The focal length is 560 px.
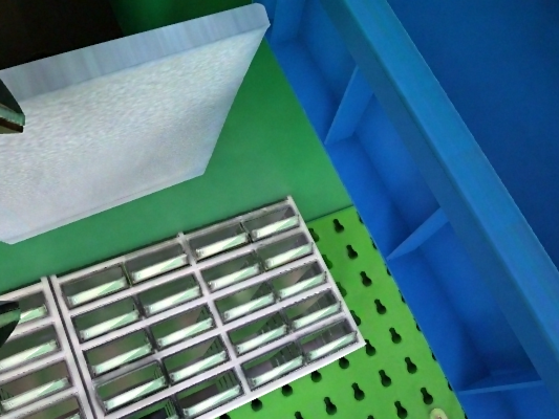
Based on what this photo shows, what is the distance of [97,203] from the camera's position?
19.16 inches

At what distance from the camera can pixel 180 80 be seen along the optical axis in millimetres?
264

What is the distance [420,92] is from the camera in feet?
0.777

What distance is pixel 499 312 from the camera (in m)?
0.261

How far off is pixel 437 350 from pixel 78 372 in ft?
1.492

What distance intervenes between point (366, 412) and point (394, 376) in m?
0.073

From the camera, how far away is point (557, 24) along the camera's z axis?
39.2 cm

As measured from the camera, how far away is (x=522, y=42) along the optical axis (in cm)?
38.2

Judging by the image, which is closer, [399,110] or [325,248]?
[399,110]

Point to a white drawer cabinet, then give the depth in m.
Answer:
[158, 321], 0.665 m

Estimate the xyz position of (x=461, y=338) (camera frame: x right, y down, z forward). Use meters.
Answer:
(0.095, 0.068, 0.297)

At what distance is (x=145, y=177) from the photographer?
459 mm

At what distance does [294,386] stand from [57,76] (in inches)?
27.26

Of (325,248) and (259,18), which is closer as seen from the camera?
(259,18)

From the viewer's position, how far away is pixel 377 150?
317 mm

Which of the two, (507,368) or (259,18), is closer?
(259,18)

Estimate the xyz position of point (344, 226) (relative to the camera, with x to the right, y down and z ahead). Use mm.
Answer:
(110, 29, 958)

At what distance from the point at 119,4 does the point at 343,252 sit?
675 millimetres
